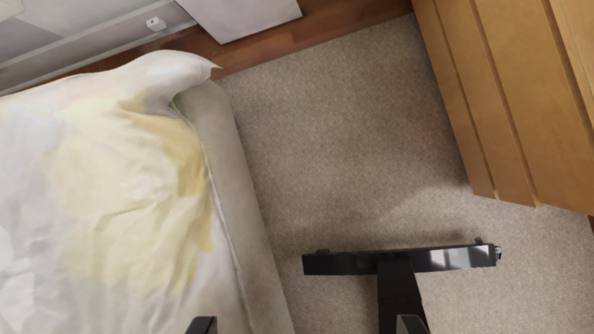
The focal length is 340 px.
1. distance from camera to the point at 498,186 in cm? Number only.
85.7
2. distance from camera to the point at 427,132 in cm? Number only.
116.0
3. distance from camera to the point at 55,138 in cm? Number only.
64.2
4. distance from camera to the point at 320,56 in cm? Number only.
122.9
